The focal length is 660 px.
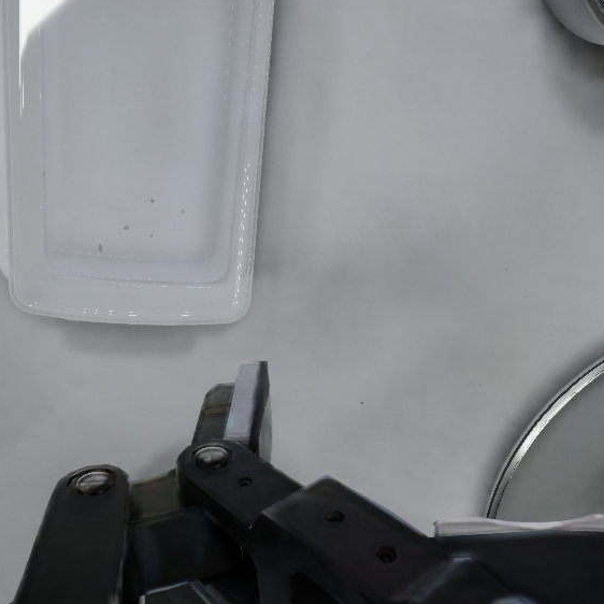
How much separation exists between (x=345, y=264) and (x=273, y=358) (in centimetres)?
5.7

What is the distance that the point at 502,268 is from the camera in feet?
1.062

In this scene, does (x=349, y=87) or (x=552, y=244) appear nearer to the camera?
(x=349, y=87)

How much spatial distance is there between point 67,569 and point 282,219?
22.2 cm

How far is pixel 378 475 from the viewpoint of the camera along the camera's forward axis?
1.147 feet

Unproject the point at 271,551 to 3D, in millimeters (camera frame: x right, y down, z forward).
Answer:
(-4, 34, 91)

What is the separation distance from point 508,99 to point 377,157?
66mm

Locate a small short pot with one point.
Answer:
[573, 14]

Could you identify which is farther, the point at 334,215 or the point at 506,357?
the point at 506,357

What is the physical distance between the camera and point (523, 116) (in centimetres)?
30.0

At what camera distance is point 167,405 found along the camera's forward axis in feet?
1.030

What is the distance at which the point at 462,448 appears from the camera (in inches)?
13.94

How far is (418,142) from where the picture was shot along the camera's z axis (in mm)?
295

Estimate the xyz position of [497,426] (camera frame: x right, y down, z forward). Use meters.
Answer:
(0.104, 0.066, 0.353)

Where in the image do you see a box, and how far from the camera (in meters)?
(112,160), 0.195 meters

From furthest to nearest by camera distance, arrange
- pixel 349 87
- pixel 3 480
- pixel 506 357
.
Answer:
1. pixel 506 357
2. pixel 3 480
3. pixel 349 87

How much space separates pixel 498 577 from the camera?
87mm

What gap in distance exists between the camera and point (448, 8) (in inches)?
10.96

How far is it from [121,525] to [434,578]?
0.046 meters
